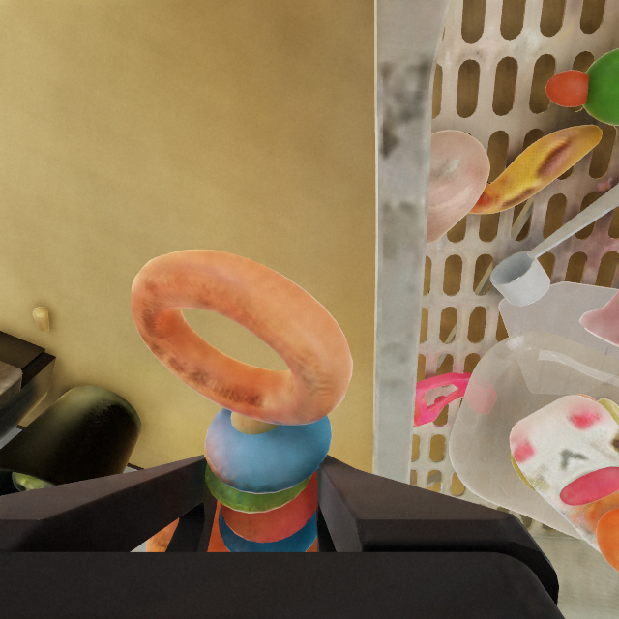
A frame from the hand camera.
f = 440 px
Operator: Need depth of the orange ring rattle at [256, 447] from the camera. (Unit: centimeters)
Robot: approximately 9.7 centimeters
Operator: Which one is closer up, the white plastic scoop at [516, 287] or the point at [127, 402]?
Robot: the white plastic scoop at [516, 287]
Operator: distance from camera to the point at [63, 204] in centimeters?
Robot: approximately 26.5 centimeters
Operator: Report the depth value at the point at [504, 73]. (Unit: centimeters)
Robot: approximately 21.0 centimeters
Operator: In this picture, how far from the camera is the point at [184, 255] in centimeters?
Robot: approximately 8.3 centimeters
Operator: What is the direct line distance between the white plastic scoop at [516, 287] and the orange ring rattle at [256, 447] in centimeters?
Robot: approximately 15.3 centimeters
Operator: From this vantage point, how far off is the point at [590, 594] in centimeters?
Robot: approximately 26.0 centimeters
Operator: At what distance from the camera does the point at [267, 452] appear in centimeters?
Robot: approximately 9.6 centimeters
